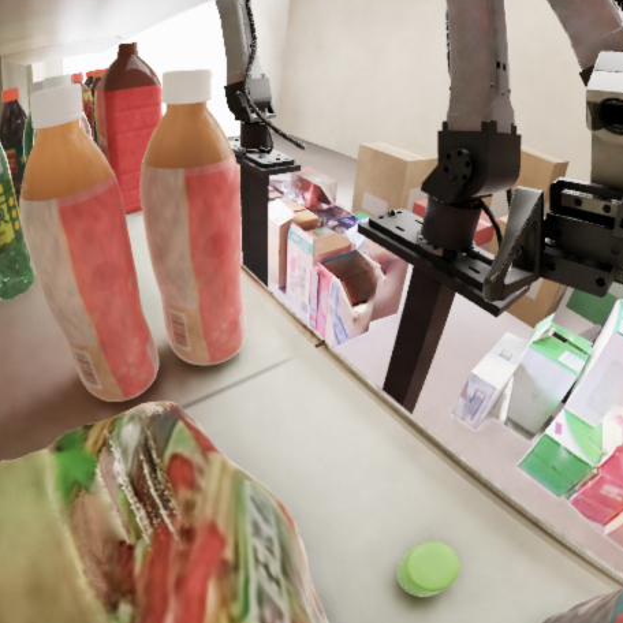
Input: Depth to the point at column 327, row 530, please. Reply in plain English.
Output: I'd estimate 18.6cm.
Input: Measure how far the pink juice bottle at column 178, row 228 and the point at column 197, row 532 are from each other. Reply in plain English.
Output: I get 15.7cm.
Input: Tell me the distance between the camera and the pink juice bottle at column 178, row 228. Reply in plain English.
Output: Roughly 20.1cm.
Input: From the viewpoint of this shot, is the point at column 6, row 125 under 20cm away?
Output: nope
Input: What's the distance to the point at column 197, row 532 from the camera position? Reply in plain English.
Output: Approximately 12.9cm.
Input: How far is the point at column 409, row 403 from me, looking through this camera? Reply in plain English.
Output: The depth is 56.1cm.
